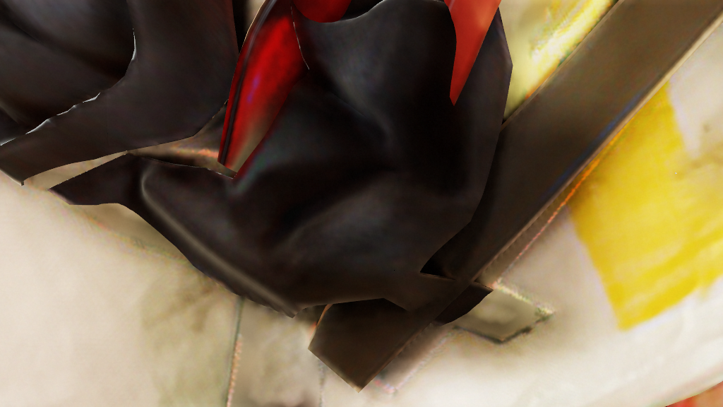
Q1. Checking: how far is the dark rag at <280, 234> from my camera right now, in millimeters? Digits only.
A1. 157

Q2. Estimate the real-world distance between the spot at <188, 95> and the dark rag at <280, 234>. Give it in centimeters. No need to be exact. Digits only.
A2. 4

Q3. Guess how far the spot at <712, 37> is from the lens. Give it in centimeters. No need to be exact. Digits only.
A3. 18

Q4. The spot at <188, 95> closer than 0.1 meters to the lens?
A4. nope

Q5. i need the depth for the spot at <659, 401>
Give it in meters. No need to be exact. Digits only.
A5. 0.19

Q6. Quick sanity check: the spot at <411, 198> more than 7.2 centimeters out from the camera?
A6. yep

